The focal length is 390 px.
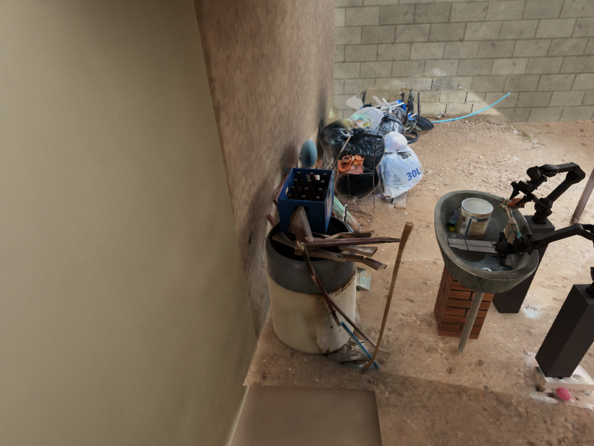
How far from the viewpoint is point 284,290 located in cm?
231.8

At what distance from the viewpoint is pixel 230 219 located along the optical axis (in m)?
1.916

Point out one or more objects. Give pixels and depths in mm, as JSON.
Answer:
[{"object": "wooden pole", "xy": [403, 241], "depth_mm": 1849}, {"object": "white sack", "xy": [405, 168], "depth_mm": 3983}, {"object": "wooden plank", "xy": [368, 252], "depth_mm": 2059}, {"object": "blue plastic crate", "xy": [314, 202], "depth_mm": 2234}]

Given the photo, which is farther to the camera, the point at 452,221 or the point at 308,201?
the point at 452,221

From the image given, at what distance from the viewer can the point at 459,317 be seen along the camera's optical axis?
2584 mm

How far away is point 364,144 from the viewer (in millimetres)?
3968

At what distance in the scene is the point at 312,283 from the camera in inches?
87.69

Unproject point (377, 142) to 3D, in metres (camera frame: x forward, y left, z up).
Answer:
(3.965, -0.826, 0.820)

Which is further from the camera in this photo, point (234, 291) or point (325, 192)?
point (325, 192)

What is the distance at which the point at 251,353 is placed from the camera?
2477 mm

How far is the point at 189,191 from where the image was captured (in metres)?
1.482

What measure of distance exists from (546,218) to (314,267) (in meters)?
1.576

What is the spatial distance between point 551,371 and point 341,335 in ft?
4.097

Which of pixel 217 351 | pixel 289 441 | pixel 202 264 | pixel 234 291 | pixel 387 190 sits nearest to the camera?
pixel 202 264

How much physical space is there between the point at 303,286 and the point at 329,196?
57.8cm

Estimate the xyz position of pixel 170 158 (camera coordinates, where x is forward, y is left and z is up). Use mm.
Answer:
(1328, 433, 219)

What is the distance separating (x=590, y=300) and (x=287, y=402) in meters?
1.757

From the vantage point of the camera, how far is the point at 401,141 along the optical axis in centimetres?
406.0
